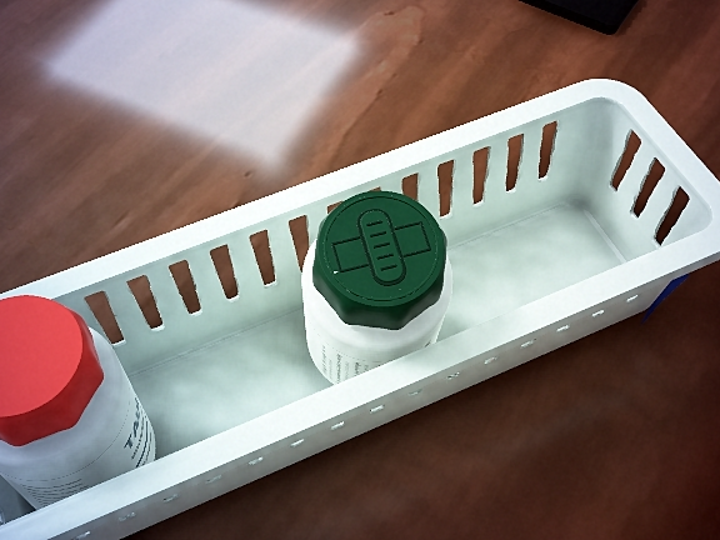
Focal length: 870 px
Camera-to-spot at (30, 253) range?
Answer: Roughly 343 mm from the viewpoint.
What distance is there between the white basket seen at (255, 364) and the spot at (359, 421)?
Answer: About 49 mm apart.
Estimate depth: the white basket seen at (255, 364).
Answer: The white basket seen at (255, 364) sits about 310 mm away.
Which is nearer to us in this shot, the spot at (26, 124) or the spot at (686, 219)?
Answer: The spot at (686, 219) is in front.
checking depth order, the spot at (359, 421) or the spot at (633, 10) nearer the camera?
Answer: The spot at (359, 421) is closer to the camera.
Is the spot at (534, 395) less than 100 mm away from where the picture was taken? (yes/no)
Answer: No
